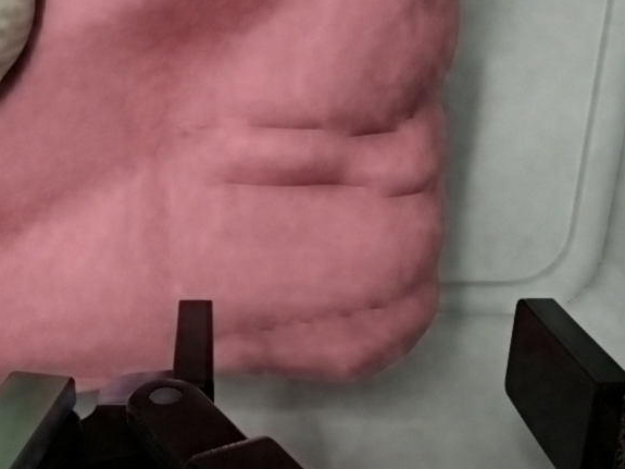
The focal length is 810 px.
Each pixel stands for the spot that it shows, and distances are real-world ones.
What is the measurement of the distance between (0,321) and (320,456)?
0.09m

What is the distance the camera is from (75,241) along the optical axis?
189 mm

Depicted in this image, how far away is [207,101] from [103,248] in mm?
42

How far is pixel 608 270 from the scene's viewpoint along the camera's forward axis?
293 millimetres

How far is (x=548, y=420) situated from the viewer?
152 mm

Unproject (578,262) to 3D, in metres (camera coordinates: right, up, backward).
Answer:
(0.092, -0.011, -0.299)

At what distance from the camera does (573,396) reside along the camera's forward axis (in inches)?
5.61

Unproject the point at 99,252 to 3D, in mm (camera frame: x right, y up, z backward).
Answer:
(-51, -4, -190)

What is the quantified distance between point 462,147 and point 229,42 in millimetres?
119

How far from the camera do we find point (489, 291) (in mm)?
300

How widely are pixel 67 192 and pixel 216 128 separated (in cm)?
3.8

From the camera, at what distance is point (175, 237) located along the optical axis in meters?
0.20

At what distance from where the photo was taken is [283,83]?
180 mm

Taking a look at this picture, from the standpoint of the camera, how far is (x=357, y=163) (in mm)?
191

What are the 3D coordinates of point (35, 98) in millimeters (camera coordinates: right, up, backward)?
(-61, 30, -175)

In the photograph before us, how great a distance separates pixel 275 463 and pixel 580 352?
0.07 meters

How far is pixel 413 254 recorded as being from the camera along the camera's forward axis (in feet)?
0.64

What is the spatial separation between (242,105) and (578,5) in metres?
0.13
